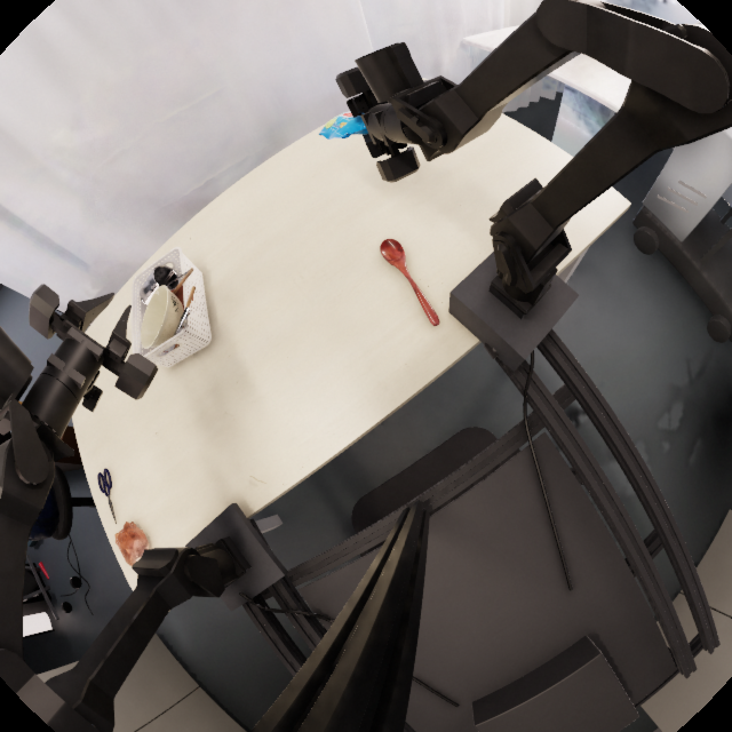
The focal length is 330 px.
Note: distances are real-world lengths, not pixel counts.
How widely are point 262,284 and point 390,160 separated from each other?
0.333 meters

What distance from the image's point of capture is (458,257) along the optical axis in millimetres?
538

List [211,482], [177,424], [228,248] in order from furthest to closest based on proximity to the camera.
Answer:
1. [228,248]
2. [177,424]
3. [211,482]

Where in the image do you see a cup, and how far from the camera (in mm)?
[158, 278], 609 mm

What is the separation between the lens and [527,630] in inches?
14.38

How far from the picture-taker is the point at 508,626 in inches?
14.80

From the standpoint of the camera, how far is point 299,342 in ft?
1.819

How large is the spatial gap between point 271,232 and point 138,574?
0.650m

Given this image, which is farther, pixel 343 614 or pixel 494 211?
pixel 494 211

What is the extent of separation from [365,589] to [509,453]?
373 mm

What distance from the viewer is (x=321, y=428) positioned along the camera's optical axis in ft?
1.664

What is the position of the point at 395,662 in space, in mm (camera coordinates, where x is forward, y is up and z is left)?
(92, -116, -11)

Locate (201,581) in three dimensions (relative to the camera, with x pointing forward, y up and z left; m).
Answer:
(0.315, -0.268, 0.204)

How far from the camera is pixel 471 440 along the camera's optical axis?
3.197 feet

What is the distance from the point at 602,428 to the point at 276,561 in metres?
0.543

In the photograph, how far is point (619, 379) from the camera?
1080mm

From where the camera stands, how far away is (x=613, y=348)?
1.116 m

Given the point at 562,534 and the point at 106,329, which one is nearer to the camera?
the point at 562,534
